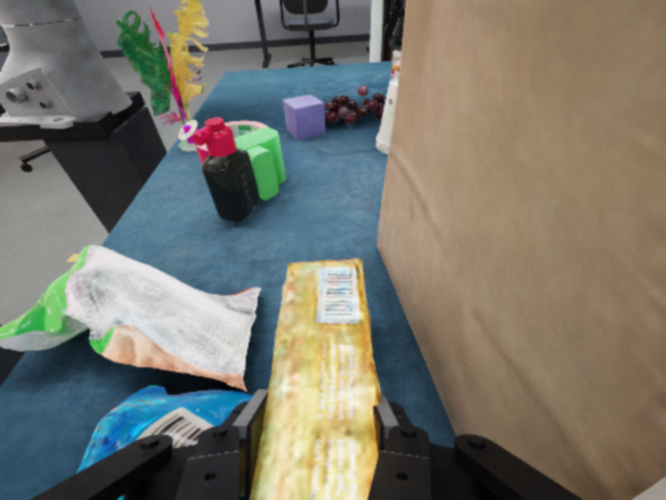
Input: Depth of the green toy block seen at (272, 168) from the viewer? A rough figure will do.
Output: 14 inches
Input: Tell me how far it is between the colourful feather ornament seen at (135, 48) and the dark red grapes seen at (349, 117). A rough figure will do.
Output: 12 inches
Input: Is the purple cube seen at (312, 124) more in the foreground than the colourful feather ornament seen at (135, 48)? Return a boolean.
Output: false
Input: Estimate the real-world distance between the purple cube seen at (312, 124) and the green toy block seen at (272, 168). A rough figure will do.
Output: 7 inches
